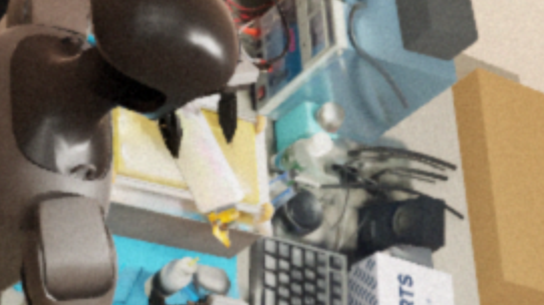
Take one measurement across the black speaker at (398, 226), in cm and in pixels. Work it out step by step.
Physical size ~ 12.6 cm
Endpoints: (357, 230), (445, 222)
Size in the image = sqrt((445 - 357)**2 + (230 - 222)**2) = 88 px
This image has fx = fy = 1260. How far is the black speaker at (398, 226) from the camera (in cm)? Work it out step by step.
Distance = focal length * physical size / size in the image = 1260 * 12.6 / 88 = 180.4 cm
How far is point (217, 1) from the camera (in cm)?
110.5
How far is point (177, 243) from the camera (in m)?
1.585
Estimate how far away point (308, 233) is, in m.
1.694
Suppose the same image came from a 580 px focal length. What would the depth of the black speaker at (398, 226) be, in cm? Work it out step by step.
Distance = focal length * physical size / size in the image = 580 * 12.6 / 88 = 83.0 cm
